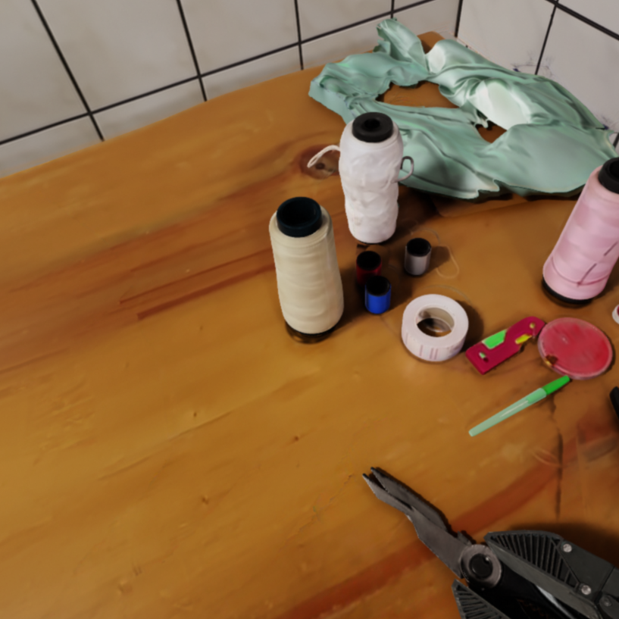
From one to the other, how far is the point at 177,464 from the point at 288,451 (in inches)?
3.40

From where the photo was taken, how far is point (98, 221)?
0.566 m

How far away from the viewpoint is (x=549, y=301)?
1.493ft

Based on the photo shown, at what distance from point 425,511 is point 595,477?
0.125 meters

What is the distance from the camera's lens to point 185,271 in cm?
51.4

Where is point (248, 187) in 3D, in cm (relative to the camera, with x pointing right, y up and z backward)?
(-7.0, 13.9, -57.6)

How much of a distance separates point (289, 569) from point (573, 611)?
0.177 meters

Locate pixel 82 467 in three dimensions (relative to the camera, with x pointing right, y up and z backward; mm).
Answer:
(-178, -123, -410)

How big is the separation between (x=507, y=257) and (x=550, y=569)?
0.276 meters

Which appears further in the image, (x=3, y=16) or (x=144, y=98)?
(x=144, y=98)

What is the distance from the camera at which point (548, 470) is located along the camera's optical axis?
37.6 cm

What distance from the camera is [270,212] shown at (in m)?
0.550

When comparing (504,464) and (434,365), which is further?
(434,365)

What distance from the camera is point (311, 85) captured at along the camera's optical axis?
2.145ft

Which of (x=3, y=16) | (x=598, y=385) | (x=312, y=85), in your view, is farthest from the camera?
(x=3, y=16)

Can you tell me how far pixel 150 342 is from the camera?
47.0 cm

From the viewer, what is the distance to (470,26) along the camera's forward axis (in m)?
1.112

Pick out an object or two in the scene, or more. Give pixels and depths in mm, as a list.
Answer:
- white label roll (432,347): 415 mm
- pink thread cone (586,255): 405 mm
- cream thread cone (320,276): 394 mm
- white thread cone (361,142): 410 mm
- pinkish-red round disc (574,360): 414 mm
- mint fabric (440,147): 548 mm
